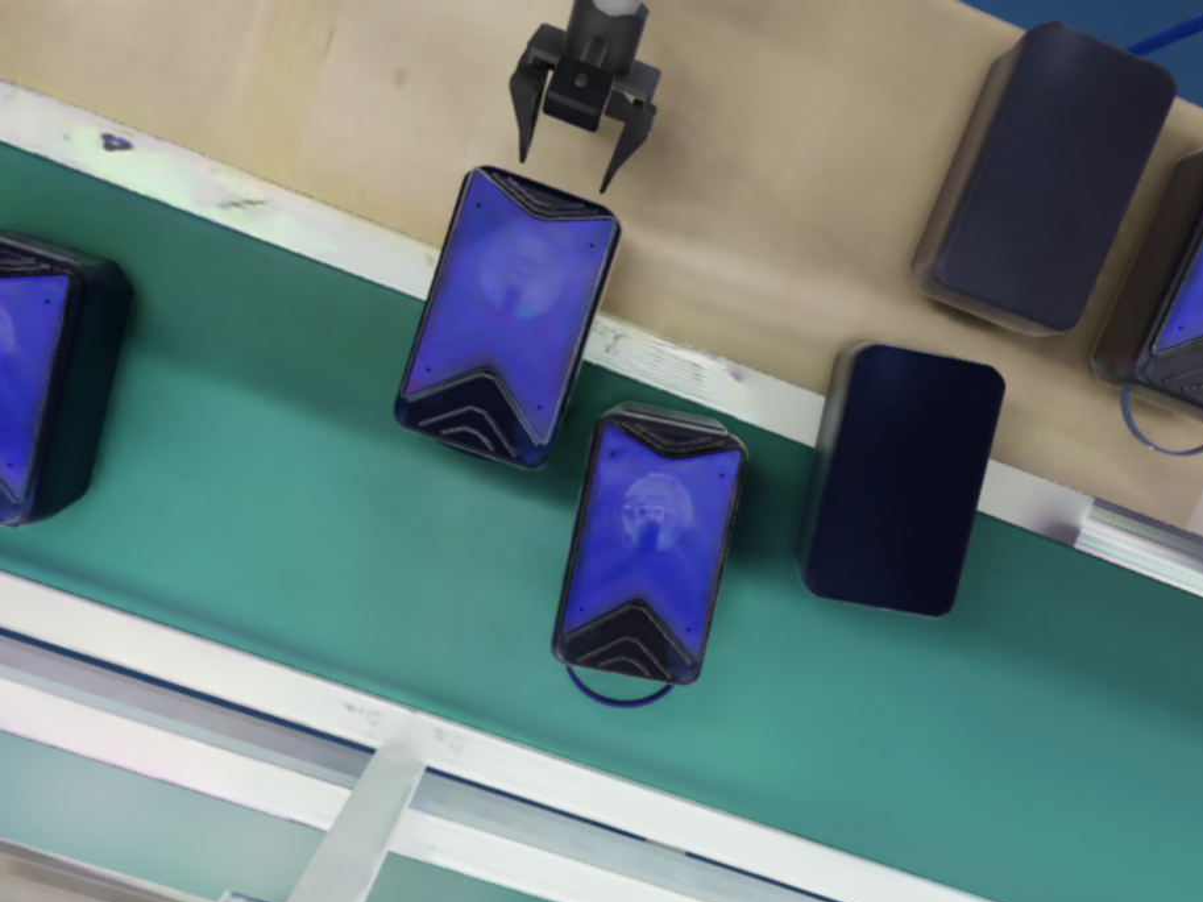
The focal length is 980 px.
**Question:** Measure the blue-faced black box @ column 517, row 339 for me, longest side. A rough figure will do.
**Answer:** Roughly 23cm.

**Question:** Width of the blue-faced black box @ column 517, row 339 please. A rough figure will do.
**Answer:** About 14cm across.

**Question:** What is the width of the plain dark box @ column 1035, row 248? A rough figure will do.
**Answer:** About 16cm across.

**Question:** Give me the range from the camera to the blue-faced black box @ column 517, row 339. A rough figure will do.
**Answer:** I'd say 82cm.

